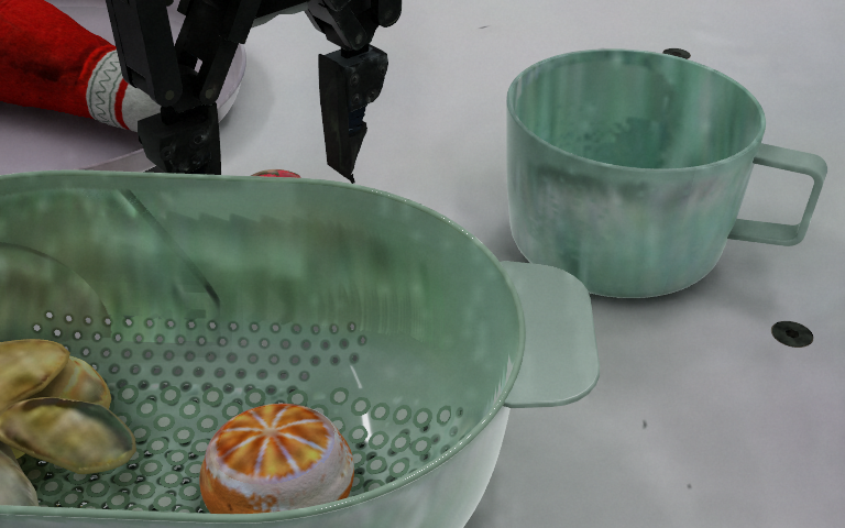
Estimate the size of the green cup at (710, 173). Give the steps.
Physical size ≈ 14.9 cm
Edge pixels: (506, 173), (827, 173)
Apparent size = 827 - 506 = 321 px
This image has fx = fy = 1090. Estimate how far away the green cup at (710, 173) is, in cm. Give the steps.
Depth = focal length * physical size / apparent size = 1090 * 14.9 / 321 = 50.6 cm
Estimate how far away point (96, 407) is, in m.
0.40
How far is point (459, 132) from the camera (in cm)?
67.0
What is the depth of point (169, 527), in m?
0.30
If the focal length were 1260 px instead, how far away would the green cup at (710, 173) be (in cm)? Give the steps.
Depth = focal length * physical size / apparent size = 1260 * 14.9 / 321 = 58.5 cm
